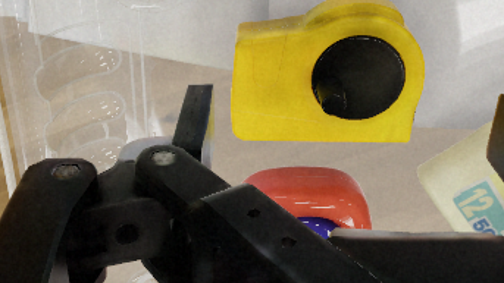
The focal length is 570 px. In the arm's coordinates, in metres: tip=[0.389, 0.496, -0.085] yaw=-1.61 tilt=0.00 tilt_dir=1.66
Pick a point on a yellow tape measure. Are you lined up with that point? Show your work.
Yellow tape measure: at (338, 66)
Where the gripper would land: (344, 92)
Error right in the picture ~ -0.002 m
Error up in the picture ~ 0.007 m
Picture right, in the arm's axes = (cos(yaw), sin(yaw)) = (cos(-1.61), sin(-1.61)) = (-0.039, -0.999)
Picture up, in the arm's axes = (-sin(yaw), cos(yaw)) = (0.999, -0.039)
Move = error right * picture right + error up * picture up = -0.002 * (-0.039, -0.999) + 0.007 * (0.999, -0.039) = (0.007, 0.002) m
New position = tip + move = (0.389, 0.496) + (0.007, 0.002) = (0.396, 0.498) m
Distance to move = sqrt(0.007**2 + 0.002**2) = 0.007 m
Lined up (within 0.02 m)? 0.007 < 0.02, so yes
